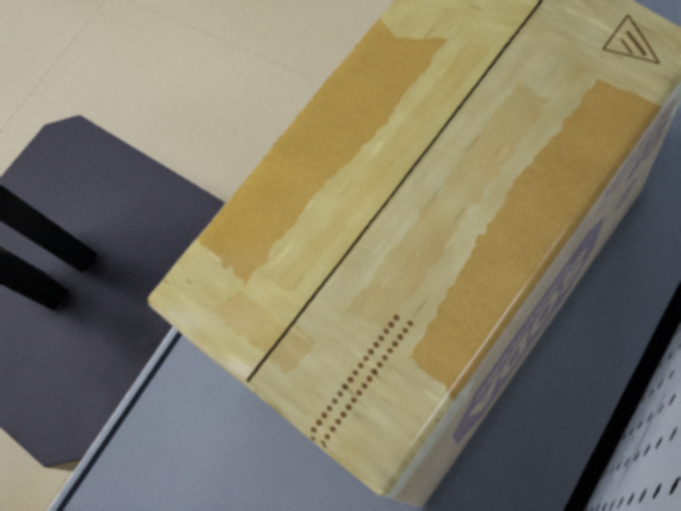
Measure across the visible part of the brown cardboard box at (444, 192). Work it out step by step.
Real span ~ 18.1 cm
Edge pixels: (318, 89), (569, 294)
Span in the image = sqrt((569 - 318)**2 + (294 - 89)**2) = 324 px
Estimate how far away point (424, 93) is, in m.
0.34
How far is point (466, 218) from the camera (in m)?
0.31
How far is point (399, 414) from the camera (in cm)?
29.2
